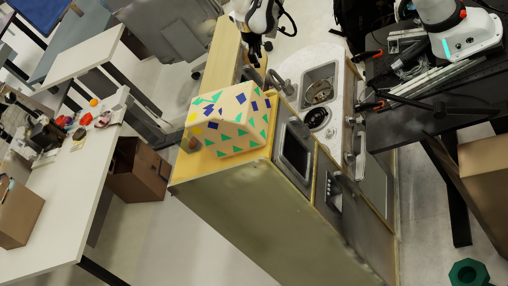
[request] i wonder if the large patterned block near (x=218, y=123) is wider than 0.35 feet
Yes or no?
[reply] Yes
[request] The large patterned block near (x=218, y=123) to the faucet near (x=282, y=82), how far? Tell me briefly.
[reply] Around 2.9 feet, point to point.
